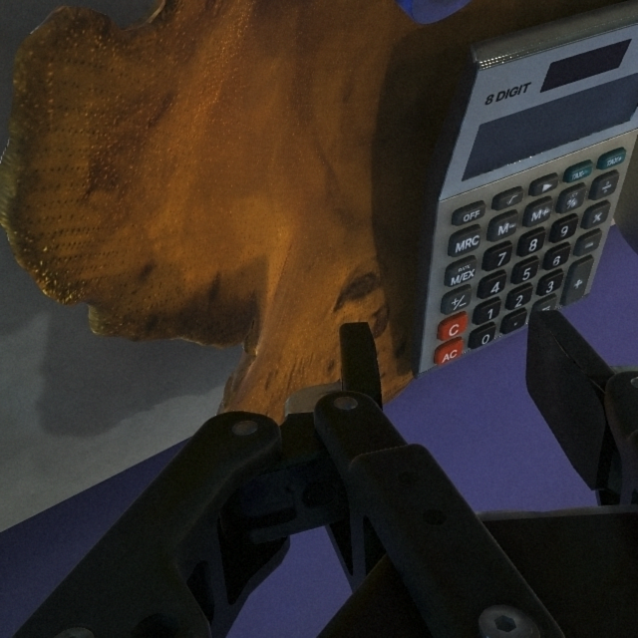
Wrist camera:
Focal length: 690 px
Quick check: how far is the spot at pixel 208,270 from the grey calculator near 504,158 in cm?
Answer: ~13.0 centimeters
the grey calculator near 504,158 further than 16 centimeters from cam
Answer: yep
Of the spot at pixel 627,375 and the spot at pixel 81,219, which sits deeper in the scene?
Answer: the spot at pixel 627,375
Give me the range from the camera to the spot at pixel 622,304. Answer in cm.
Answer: ~56.3 centimeters
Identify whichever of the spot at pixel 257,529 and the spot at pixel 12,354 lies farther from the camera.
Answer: the spot at pixel 12,354
